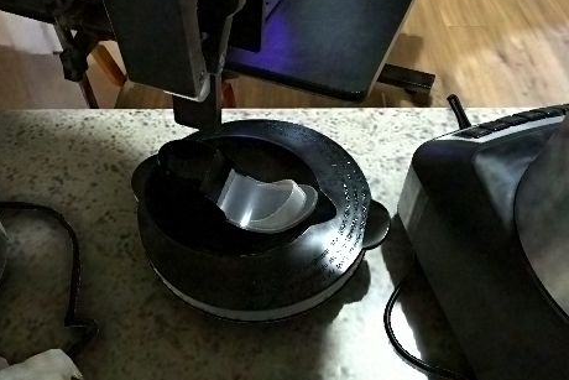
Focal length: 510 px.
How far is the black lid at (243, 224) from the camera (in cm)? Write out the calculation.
Actual size ≈ 14.7 cm
Edge pixels: (148, 259), (365, 180)
Apparent size = sqrt((365 - 148)^2 + (259 - 180)^2) = 231 px
Distance = focal length * actual size / apparent size = 510 * 14.7 / 231 = 32.5 cm
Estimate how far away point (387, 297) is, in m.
0.32
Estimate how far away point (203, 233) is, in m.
0.34
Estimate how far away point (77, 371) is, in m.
0.27
